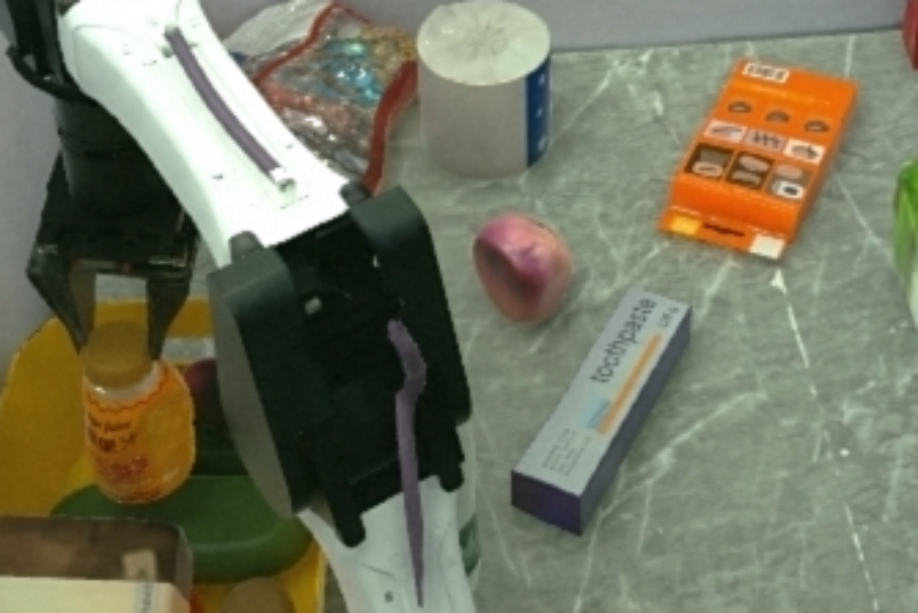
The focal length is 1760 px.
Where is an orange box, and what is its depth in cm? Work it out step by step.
Location: (776, 111)
Edge pixels: (700, 132), (824, 185)
Apparent size = √((824 − 700)² + (185 − 132)²) = 135 px
True size ≈ 10.6 cm
Depth = focal length × true size / apparent size = 1760 × 10.6 / 135 = 138.2 cm
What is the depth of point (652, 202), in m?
1.384
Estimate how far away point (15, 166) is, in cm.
124.4
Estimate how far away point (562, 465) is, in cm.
114.0
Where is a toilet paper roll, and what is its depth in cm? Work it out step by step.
Location: (490, 119)
Edge pixels: (483, 0), (483, 181)
Apparent size = 181 − 0 = 181 px
True size ≈ 14.5 cm
Depth = focal length × true size / apparent size = 1760 × 14.5 / 181 = 141.0 cm
